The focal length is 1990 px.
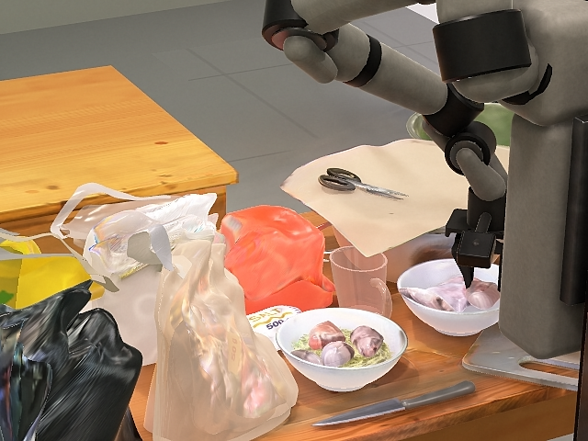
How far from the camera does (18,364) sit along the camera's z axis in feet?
6.942

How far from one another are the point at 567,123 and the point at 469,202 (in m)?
0.367

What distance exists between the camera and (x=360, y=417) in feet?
7.696

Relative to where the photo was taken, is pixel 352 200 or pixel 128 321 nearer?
pixel 128 321

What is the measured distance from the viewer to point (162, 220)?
2508 millimetres

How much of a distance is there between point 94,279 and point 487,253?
1.571 feet

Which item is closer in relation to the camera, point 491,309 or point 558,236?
point 558,236

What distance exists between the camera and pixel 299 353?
240.4cm

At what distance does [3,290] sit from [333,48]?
48.8 cm

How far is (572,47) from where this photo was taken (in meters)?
2.108

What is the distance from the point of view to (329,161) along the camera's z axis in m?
2.797

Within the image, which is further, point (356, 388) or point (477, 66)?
point (356, 388)

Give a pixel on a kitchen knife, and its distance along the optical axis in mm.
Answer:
[459, 390], 2404 mm

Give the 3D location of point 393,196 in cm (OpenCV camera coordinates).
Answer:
(13.6, -3.3, 271.1)

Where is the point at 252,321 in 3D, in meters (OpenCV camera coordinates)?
(-0.053, 0.126, 2.504)

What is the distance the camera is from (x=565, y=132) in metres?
2.144

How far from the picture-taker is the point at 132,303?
2403 mm

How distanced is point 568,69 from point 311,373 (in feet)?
1.669
